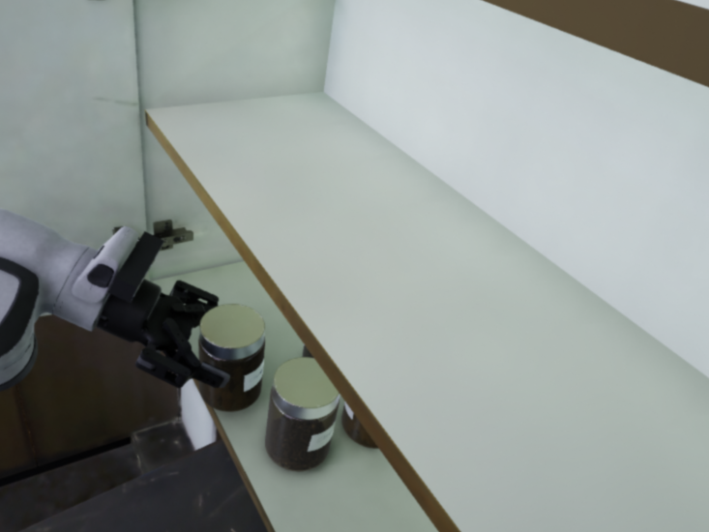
Query: What depth does the camera see the brown spice jar at (x=244, y=380) at?
Result: 701 mm
Query: What depth does the camera see the point at (x=75, y=45) at?
Result: 683 mm
Query: What depth does the camera see the point at (x=405, y=495) at?
Result: 693 mm
Query: What depth does the camera see the point at (x=19, y=137) at?
Result: 712 mm
